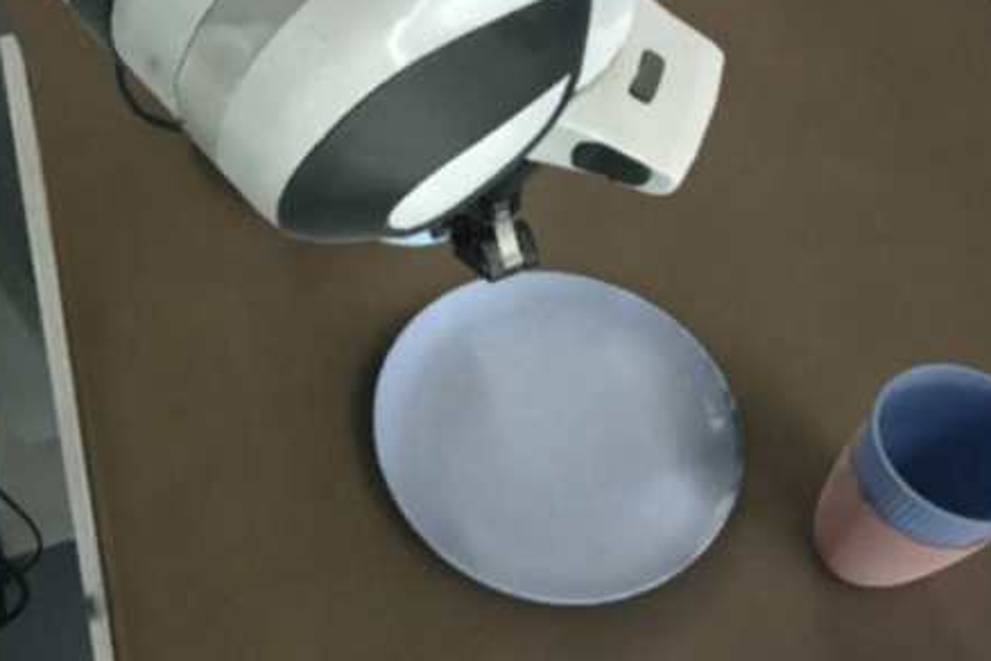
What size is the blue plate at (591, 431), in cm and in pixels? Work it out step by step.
True size: about 22.4 cm
Edge pixels: (373, 438), (742, 438)
Size in the image = 742 - 373 = 369 px
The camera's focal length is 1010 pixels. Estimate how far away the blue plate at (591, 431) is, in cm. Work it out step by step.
Distance = focal length * true size / size in the image = 1010 * 22.4 / 369 = 61.3 cm
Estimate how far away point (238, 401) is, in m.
0.674
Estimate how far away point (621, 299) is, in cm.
67.5
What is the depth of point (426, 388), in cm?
65.9
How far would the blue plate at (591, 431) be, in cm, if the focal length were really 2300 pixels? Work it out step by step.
Distance = focal length * true size / size in the image = 2300 * 22.4 / 369 = 139.6 cm
